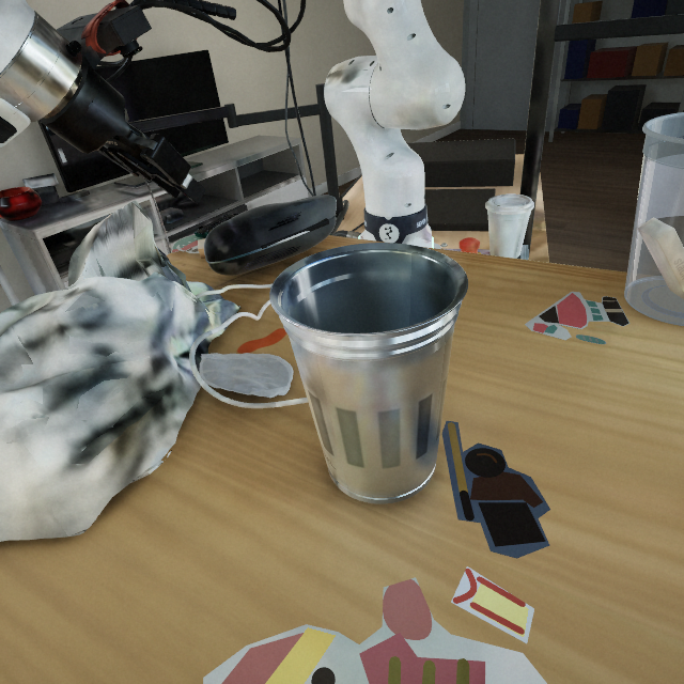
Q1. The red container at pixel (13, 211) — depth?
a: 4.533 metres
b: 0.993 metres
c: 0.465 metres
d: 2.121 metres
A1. d

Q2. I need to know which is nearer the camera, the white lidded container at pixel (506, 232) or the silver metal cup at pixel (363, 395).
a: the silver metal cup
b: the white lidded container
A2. a

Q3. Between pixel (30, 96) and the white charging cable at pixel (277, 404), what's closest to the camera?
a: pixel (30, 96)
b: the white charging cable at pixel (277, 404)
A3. b

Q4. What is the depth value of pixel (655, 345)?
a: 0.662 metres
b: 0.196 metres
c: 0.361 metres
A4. c

